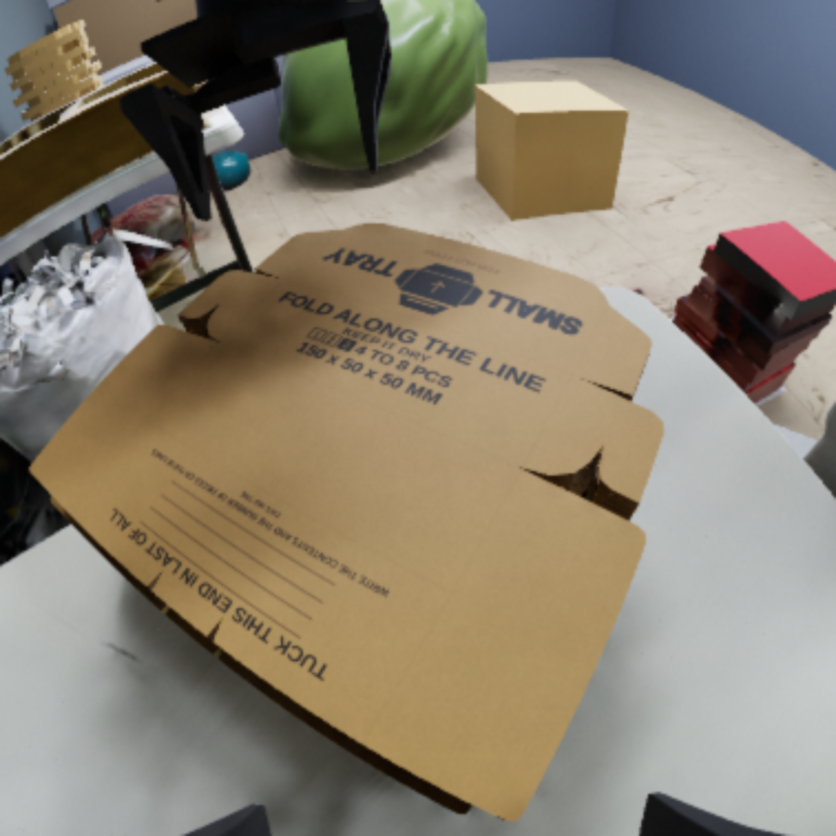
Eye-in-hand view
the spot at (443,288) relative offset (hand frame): left by 0.5 centimetres, up by 16.4 centimetres, forward by 14.2 centimetres
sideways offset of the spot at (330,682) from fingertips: left by 3.7 centimetres
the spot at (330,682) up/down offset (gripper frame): up by 1.8 centimetres
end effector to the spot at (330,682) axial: 4.5 centimetres
